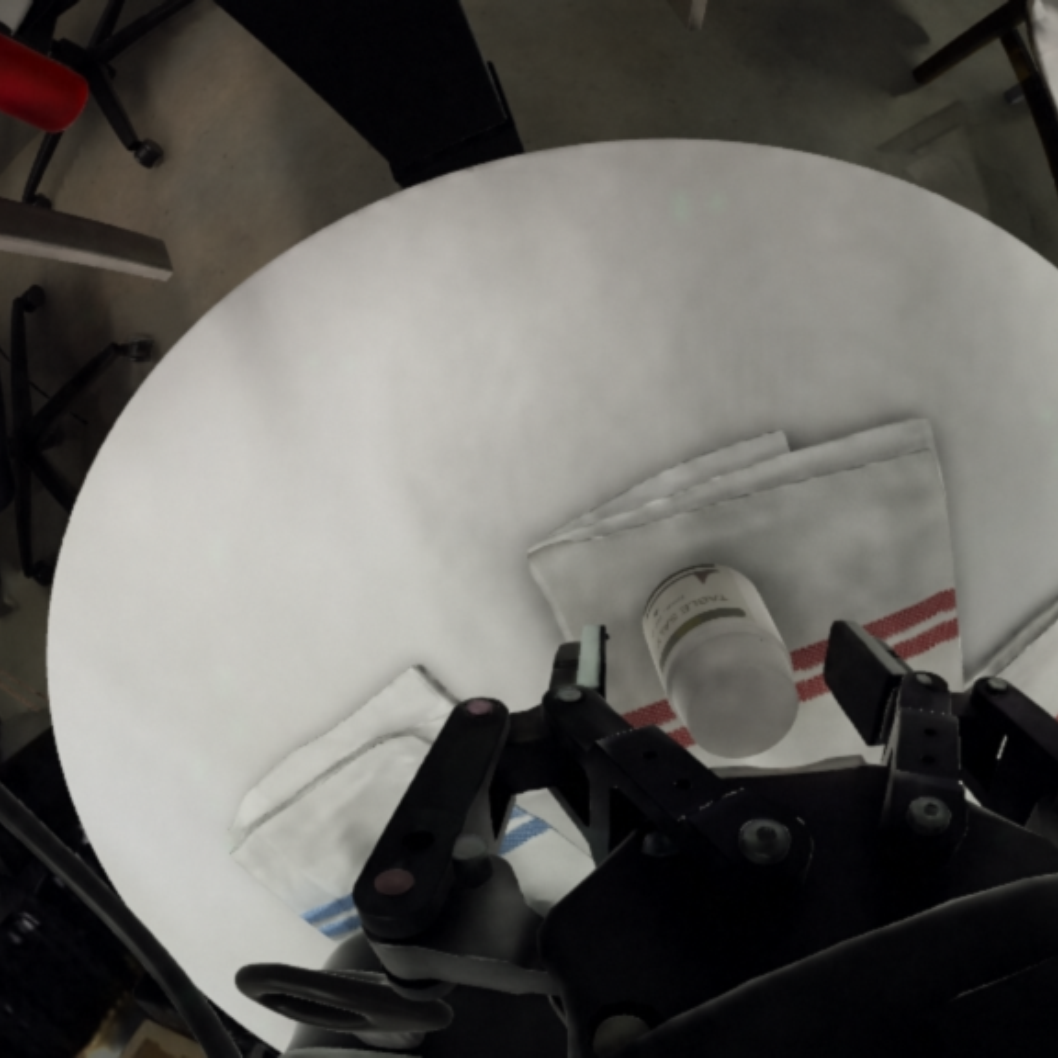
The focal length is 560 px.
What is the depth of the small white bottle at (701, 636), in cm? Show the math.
Real size: about 3.8 cm
Opposite edges: (652, 657), (767, 609)
Size in pixels = sqrt((767 - 652)^2 + (657 - 609)^2) = 125 px
Distance = focal length * real size / size in pixels = 560 * 3.8 / 125 = 17.0 cm
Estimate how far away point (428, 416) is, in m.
0.191
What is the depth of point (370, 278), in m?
0.179
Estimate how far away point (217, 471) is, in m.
0.196
